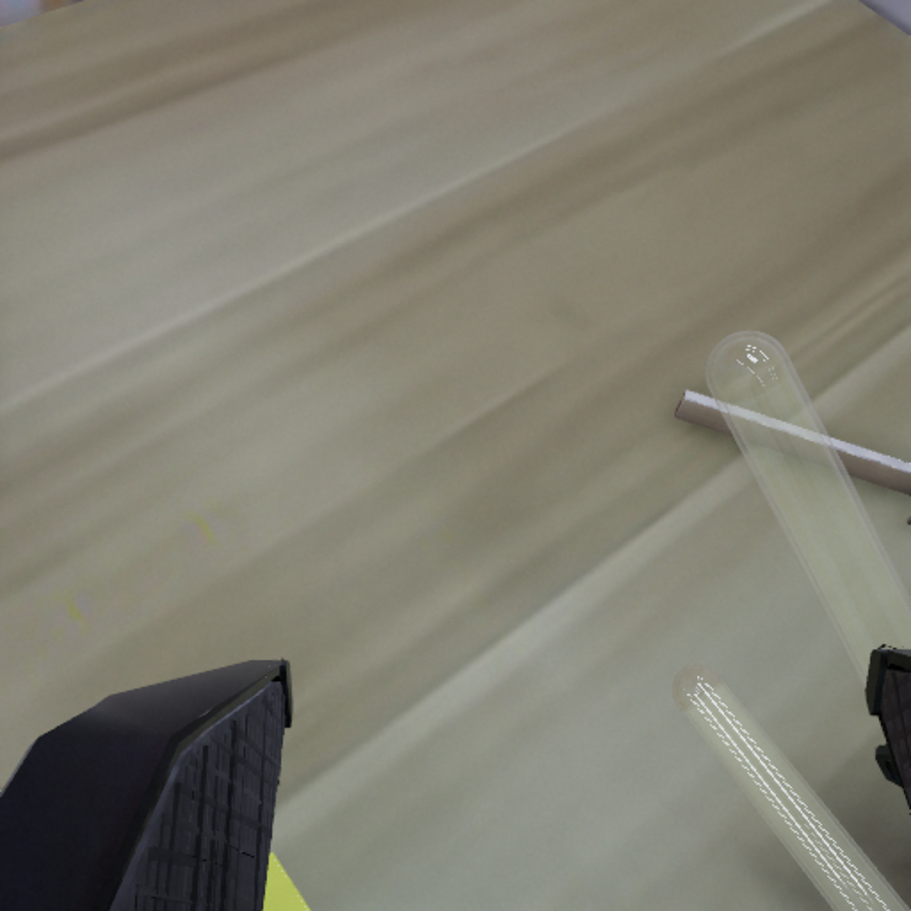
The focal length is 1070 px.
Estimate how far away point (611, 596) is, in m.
0.299
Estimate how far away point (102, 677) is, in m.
0.267
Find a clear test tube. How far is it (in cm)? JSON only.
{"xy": [814, 491], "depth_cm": 17.5}
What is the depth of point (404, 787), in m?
0.262
